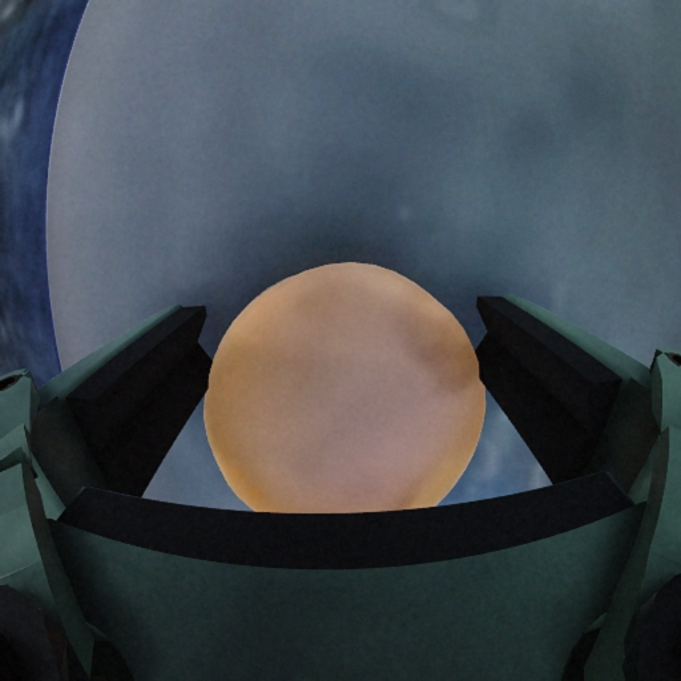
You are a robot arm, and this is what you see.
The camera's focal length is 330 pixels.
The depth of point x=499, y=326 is 7 cm.
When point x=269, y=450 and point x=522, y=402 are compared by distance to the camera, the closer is point x=522, y=402.
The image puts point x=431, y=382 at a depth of 8 cm.
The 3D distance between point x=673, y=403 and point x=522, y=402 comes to 4 cm.
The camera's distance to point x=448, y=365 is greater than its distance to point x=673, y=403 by 6 cm.
